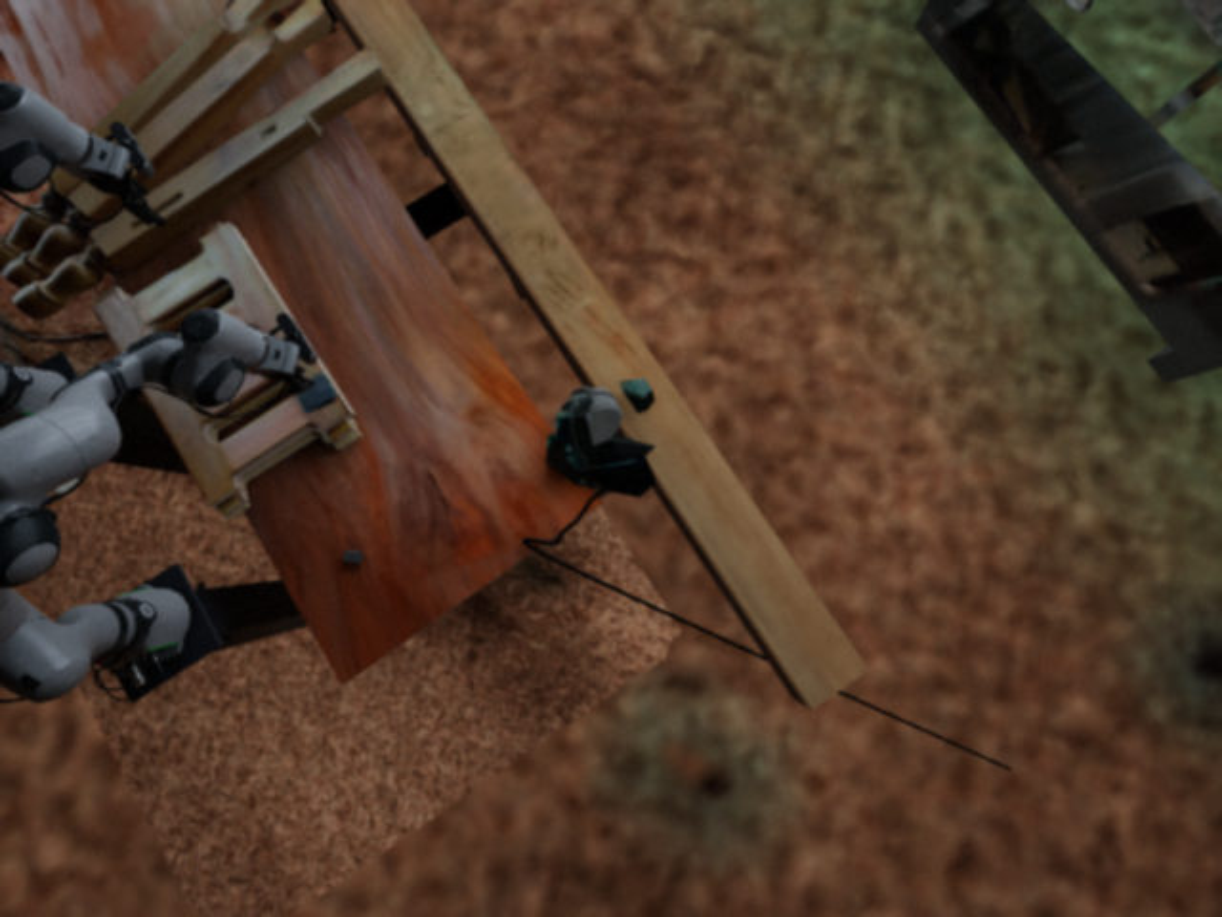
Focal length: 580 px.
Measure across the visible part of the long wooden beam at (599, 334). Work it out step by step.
Real span ≈ 19.9 cm
Edges: (565, 358), (625, 316)
Span in the image = √((625 − 565)² + (358 − 316)²) = 73 px
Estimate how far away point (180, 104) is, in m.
1.53
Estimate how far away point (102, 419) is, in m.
0.93
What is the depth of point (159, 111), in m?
1.56
